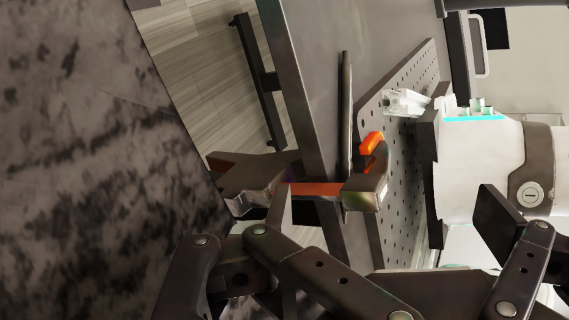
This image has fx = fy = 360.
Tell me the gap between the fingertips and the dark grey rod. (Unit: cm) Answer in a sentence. The dark grey rod sits 11.9 centimetres from the gripper's fingertips.
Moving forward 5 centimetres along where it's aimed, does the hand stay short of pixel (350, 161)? yes
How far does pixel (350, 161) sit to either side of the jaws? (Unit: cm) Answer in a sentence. With respect to the gripper tips, the lateral displacement of pixel (350, 161) is 0.7 centimetres to the left.
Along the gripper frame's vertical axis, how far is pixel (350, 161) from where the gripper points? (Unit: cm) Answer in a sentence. For the arm to point straight at pixel (350, 161), its up/down shift in the gripper's own frame is 2.8 centimetres down.
